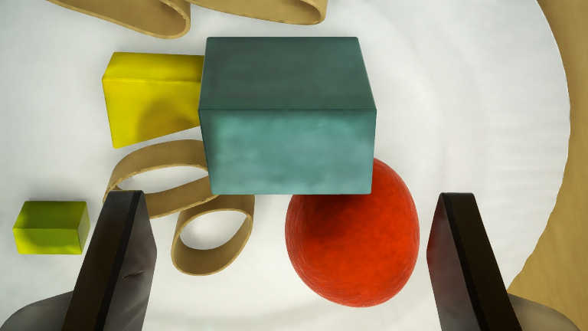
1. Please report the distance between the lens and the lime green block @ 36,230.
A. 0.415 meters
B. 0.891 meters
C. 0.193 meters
C.
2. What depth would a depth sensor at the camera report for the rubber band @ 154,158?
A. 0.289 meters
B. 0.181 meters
B.
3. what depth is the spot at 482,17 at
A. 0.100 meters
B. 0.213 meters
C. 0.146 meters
C.
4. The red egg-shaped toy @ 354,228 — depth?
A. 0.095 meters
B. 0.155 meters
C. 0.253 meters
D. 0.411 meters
B.
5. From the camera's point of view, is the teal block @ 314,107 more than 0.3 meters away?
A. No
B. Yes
A.
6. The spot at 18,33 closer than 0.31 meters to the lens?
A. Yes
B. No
A.
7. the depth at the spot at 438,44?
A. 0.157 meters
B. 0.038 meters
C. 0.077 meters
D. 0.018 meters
A.
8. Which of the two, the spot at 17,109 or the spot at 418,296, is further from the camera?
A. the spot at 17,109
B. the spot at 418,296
B.
